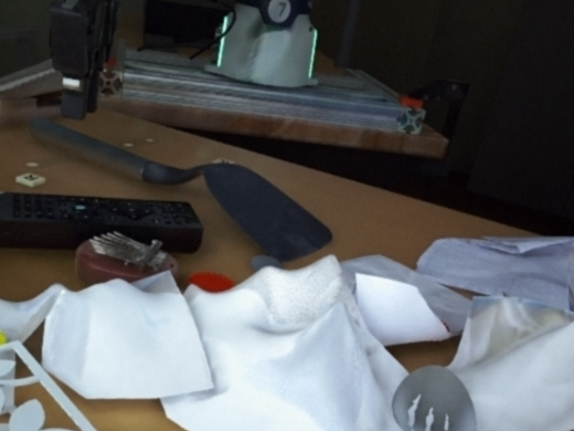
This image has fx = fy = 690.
Is the camera closer to the spatula @ (306, 234) than to the spot at (51, 293)? Answer yes or no.
no
The spot at (226, 18) is further than the spot at (395, 422) by how much?
728 millimeters
Note to self: check how much farther the spot at (120, 188) is from the camera than the white crumpled cloth @ (553, 380).
270 millimeters
farther from camera: the spot at (323, 106) than the spot at (355, 202)? Answer yes or no.
yes
